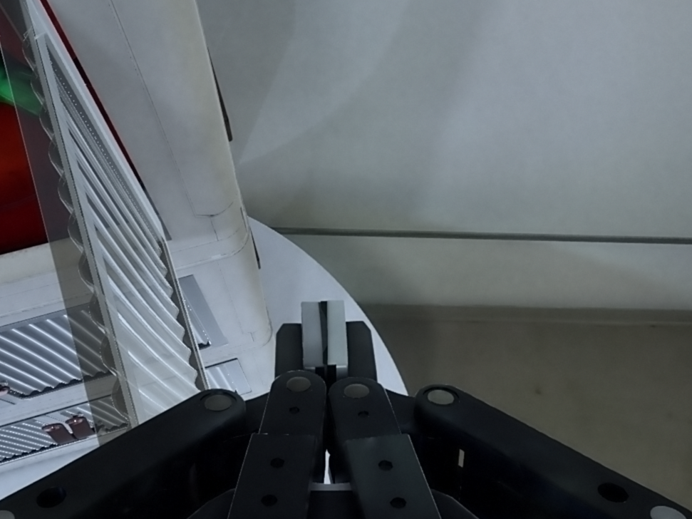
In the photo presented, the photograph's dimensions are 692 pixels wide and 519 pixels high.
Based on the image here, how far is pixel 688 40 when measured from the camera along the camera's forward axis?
715mm

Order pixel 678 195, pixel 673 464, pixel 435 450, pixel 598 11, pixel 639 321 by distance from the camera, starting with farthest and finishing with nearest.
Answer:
pixel 639 321 > pixel 673 464 > pixel 678 195 > pixel 598 11 > pixel 435 450

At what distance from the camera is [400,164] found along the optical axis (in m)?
0.962

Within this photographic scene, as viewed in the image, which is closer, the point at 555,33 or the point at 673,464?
the point at 555,33

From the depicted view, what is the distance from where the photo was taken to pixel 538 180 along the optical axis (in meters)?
1.005

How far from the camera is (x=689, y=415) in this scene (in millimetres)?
1680

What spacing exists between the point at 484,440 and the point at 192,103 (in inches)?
7.43

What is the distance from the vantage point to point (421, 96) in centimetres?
80.8

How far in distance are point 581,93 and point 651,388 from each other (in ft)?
3.706

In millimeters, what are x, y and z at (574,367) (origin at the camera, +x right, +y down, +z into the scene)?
(554, 263, 1707)

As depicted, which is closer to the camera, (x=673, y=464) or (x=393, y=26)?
(x=393, y=26)

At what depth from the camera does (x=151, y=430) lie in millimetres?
134

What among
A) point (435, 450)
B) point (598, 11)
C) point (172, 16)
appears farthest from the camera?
point (598, 11)

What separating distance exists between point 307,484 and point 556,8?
650mm

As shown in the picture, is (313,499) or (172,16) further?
(172,16)

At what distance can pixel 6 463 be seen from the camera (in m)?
0.839

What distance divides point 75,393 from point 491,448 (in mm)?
577

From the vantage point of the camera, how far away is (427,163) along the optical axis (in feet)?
3.150

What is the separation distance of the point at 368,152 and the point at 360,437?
816mm

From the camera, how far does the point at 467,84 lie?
78.6cm

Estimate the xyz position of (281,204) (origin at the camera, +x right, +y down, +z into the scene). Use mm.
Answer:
(-101, -85, 1089)

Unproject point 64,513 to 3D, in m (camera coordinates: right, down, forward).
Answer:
(-0.047, 0.042, 0.113)
